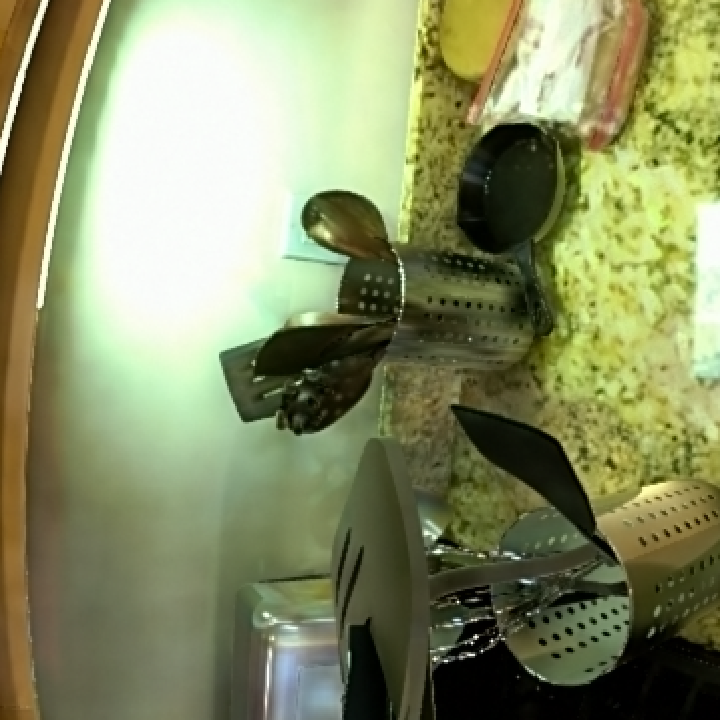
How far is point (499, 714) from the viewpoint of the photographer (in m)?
0.591

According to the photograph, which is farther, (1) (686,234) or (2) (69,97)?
(1) (686,234)

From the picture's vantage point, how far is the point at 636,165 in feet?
1.678

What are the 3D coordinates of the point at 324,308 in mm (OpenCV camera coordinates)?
(-38, -55, 642)

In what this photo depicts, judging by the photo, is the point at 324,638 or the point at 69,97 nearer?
the point at 69,97

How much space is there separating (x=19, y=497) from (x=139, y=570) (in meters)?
0.375

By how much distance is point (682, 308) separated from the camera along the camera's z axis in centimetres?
47.1

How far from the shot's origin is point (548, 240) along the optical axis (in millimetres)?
611

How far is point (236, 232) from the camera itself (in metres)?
0.582

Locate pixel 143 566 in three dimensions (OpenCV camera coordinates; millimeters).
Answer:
(-216, 215, 566)

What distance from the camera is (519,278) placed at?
2.009 feet

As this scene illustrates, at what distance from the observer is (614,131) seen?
51.9cm

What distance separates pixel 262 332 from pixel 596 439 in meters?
0.346

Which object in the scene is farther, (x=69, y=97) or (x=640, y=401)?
(x=640, y=401)

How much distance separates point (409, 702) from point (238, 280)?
539 mm

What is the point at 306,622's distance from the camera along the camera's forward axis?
48.8 cm

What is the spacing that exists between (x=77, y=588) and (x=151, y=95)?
0.490 m
